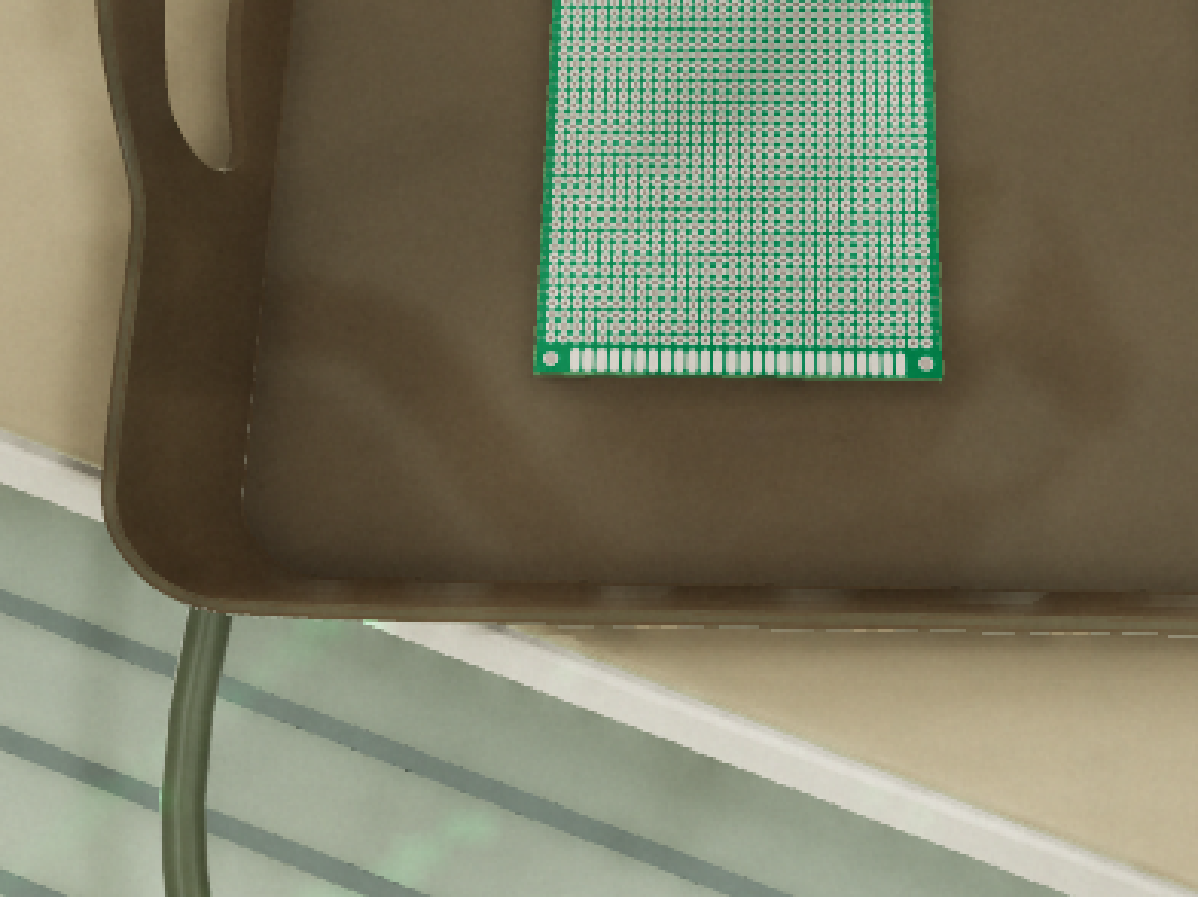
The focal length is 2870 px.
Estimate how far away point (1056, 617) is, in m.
0.507
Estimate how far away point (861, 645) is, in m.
0.537
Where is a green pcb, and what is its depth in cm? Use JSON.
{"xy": [684, 144], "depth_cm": 58.8}
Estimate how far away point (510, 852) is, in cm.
65.8
